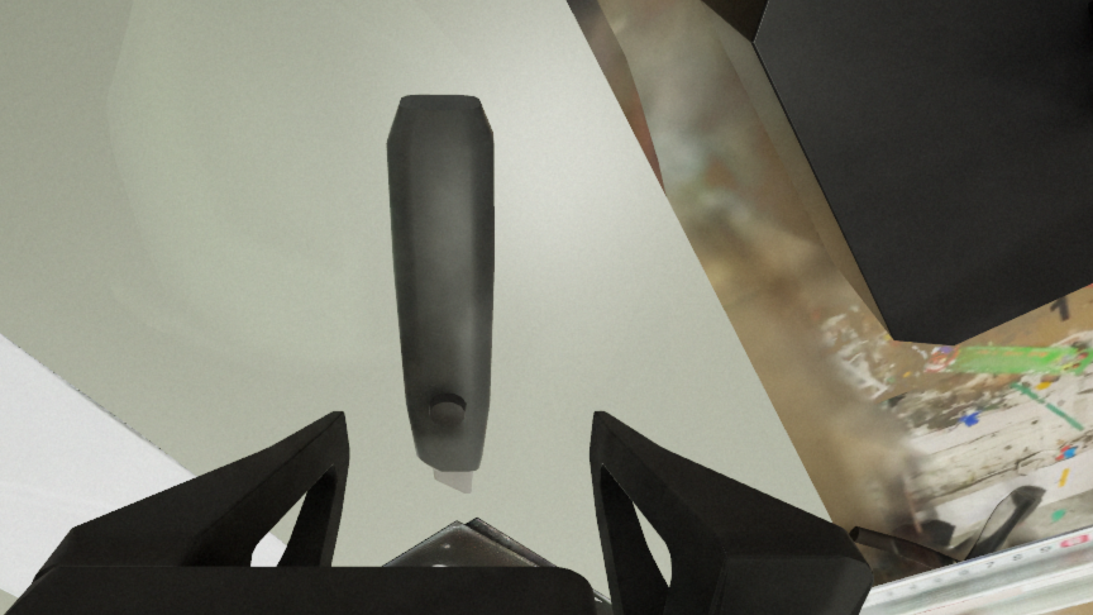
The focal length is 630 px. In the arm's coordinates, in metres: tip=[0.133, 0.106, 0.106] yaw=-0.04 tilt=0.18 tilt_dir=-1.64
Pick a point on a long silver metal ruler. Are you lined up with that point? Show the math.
Long silver metal ruler: pixel (913, 613)
Spot straight below the gripper: (471, 357)
Offset right in the image ≈ 0.194 m
Offset up in the image ≈ -0.147 m
Image right, in the arm's axes = (cos(yaw), sin(yaw)) = (cos(-0.04), sin(-0.04)) = (0.999, -0.040)
Image up, in the arm's axes = (-sin(yaw), cos(yaw)) = (0.040, 0.999)
Move = offset right · image right + offset up · image up = 0.194 · (0.999, -0.040) + (-0.147) · (0.040, 0.999) = (0.188, -0.155) m
Target = tip + move = (0.133, 0.106) + (0.188, -0.155) = (0.321, -0.049) m
Distance to move = √(0.188² + (-0.155)²) = 0.244 m
Lined up (within 0.02 m)? 0.244 ≥ 0.02, so no
